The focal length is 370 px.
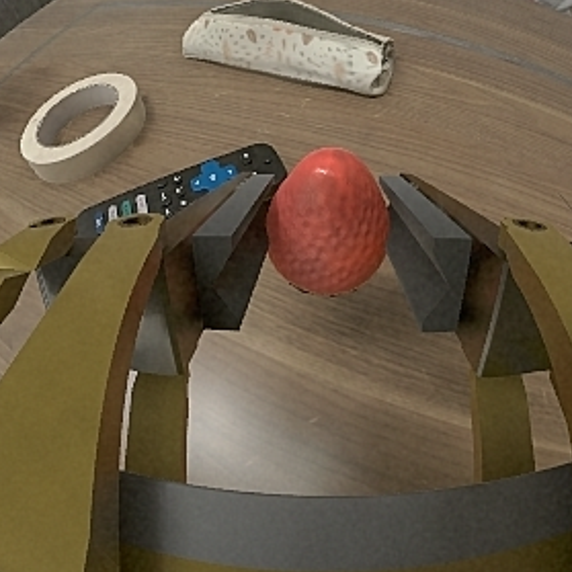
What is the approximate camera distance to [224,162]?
222mm

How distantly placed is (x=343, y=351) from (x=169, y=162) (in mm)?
178

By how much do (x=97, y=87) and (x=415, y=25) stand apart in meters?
0.34

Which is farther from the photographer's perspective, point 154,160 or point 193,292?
point 154,160

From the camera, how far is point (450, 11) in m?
0.34

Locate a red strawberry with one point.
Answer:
(320,234)

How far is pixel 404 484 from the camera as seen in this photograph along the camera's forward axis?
156 mm

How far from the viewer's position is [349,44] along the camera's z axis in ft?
0.83

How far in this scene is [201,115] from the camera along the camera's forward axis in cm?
27.1

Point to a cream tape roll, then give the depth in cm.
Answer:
[68, 167], 23.8 cm

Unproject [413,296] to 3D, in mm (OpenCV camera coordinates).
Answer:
(28, 3, 79)

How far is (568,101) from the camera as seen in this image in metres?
0.26

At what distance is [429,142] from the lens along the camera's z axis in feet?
0.80

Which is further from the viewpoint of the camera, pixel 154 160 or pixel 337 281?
pixel 154 160

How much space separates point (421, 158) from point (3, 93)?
19.56 inches

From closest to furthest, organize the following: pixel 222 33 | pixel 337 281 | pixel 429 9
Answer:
pixel 337 281
pixel 222 33
pixel 429 9

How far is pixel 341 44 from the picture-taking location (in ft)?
0.83

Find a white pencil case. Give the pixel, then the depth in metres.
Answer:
[347,60], 0.253 metres

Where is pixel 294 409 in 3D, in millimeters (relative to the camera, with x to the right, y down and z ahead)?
(4, 60, 177)

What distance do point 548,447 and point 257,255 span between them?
7.16 inches
